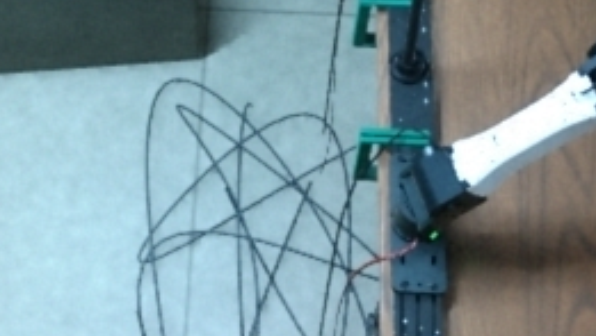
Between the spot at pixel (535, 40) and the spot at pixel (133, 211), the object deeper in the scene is the spot at pixel (133, 211).
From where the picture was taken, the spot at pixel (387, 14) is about 1.9 m away.
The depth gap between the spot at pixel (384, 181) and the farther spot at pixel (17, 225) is 0.7 m.
